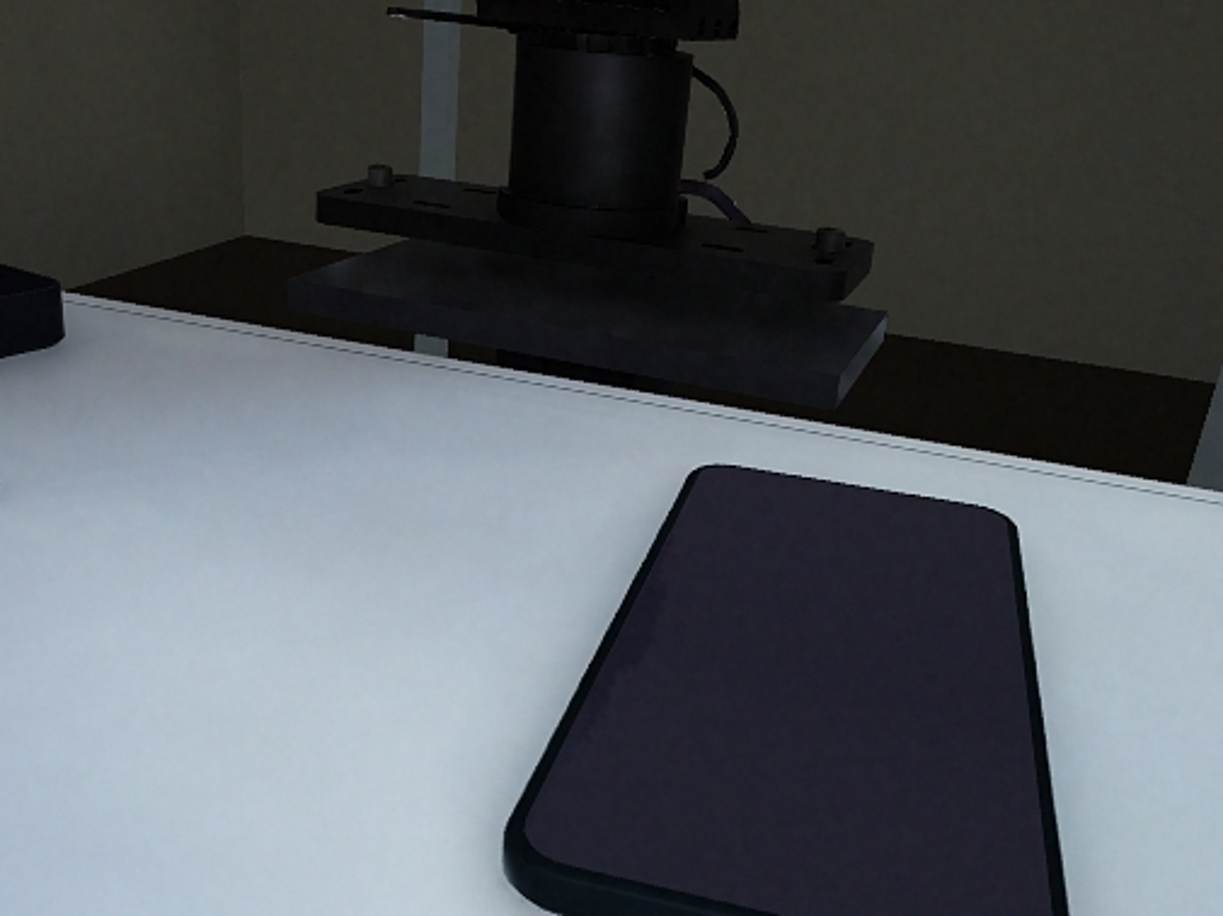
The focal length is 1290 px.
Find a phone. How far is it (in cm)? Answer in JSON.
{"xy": [827, 623], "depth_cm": 24.1}
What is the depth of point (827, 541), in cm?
27.6
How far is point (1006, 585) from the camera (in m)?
0.263
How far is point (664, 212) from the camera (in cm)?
44.9
